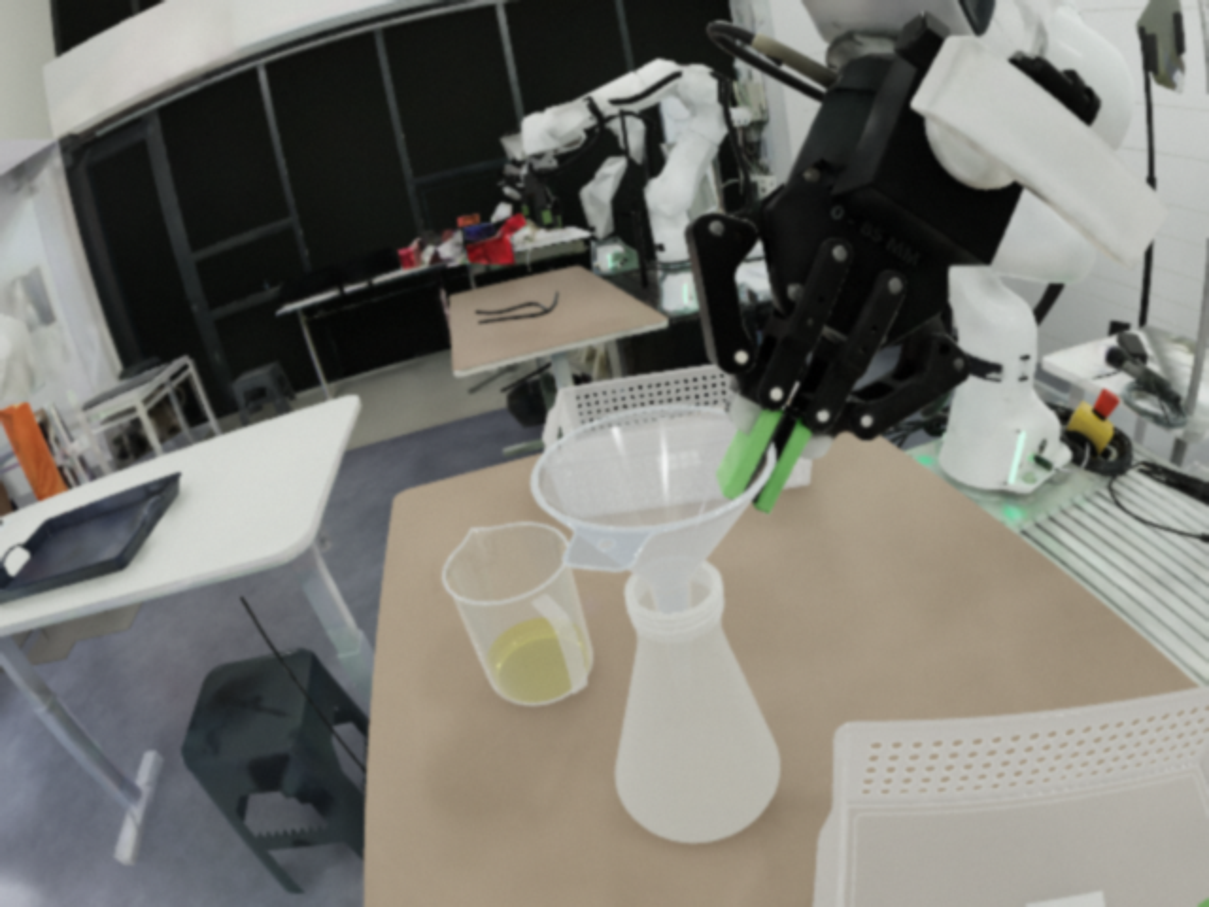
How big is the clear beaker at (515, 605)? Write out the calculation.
Real size ≈ 13.7 cm
Endpoints: (497, 527), (538, 704)
Apparent size = √((538 - 497)² + (704 - 527)²) = 182 px
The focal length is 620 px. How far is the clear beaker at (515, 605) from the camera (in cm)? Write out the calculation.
Distance from the camera = focal length · real size / apparent size = 620 · 13.7 / 182 = 46.7 cm
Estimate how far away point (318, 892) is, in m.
1.052
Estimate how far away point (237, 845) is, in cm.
115.7
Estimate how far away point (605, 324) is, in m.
1.710
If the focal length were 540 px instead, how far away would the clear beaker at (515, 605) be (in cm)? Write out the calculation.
Distance from the camera = focal length · real size / apparent size = 540 · 13.7 / 182 = 40.6 cm
